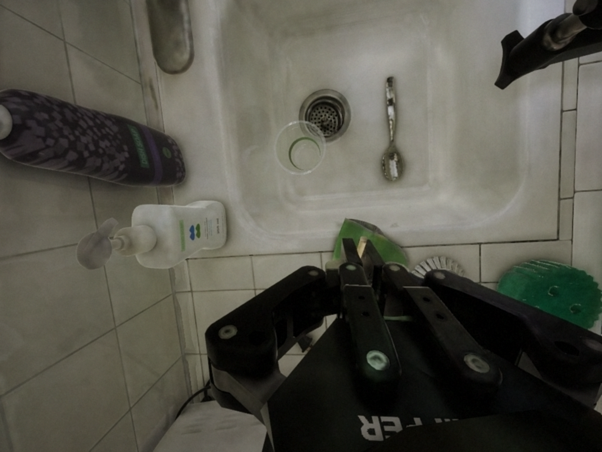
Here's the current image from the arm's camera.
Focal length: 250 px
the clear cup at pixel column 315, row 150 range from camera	56.3 cm
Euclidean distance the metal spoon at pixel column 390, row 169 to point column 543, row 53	37.0 cm
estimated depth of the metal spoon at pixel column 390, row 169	53.7 cm
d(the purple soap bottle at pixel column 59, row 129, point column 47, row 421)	27.1 cm
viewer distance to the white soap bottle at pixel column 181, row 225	28.8 cm
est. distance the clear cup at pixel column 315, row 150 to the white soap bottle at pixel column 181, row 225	36.3 cm
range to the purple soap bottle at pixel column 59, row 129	22.0 cm
